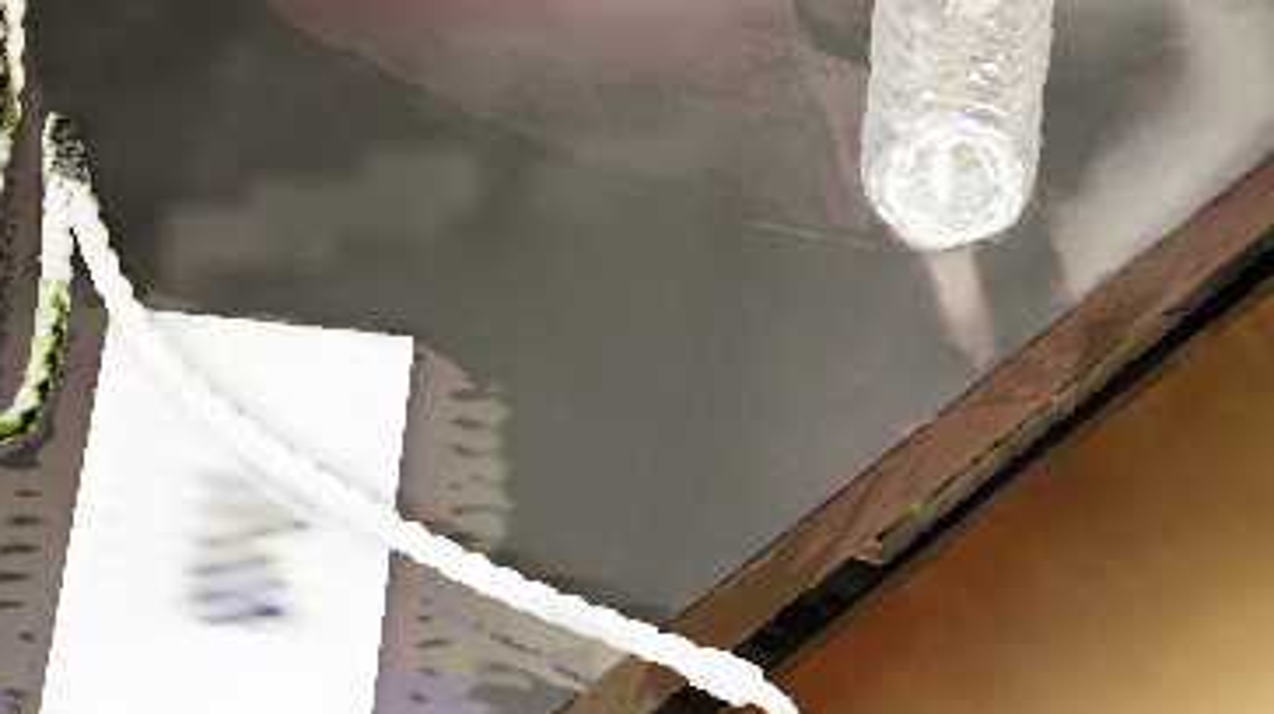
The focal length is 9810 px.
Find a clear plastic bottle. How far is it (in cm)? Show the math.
Pixel: (985, 92)
Opposite edges: (864, 113), (1038, 128)
Size in the image = √((1038 - 864)² + (128 - 113)²) = 175 px
Physical size ≈ 6.1 cm
Depth = focal length × physical size / size in the image = 9810 × 6.1 / 175 = 341.9 cm
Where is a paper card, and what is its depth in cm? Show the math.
Pixel: (288, 603)
Opposite edges: (73, 525), (384, 577)
Size in the image = √((384 - 73)² + (577 - 525)²) = 315 px
Physical size ≈ 11.1 cm
Depth = focal length × physical size / size in the image = 9810 × 11.1 / 315 = 345.7 cm
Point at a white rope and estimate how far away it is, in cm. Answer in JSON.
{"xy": [75, 190], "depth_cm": 350.7}
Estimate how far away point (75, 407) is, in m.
3.467
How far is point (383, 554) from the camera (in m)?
3.424
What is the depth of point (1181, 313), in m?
3.743
